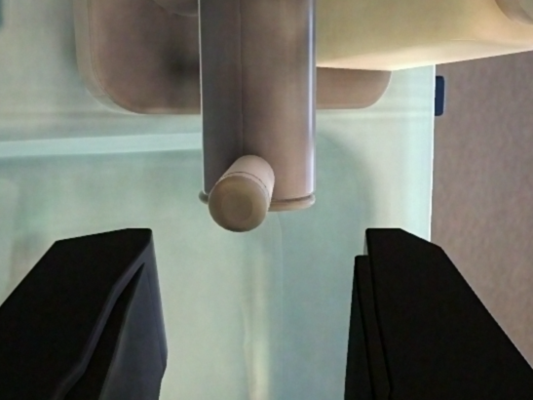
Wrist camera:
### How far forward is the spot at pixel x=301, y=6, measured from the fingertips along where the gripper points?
Close to 5.0 centimeters.

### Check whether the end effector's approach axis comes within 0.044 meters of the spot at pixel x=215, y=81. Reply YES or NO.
YES.

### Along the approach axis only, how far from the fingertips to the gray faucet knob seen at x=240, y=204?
Estimated 0.5 centimeters.

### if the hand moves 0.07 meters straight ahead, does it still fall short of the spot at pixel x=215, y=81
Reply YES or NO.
NO.

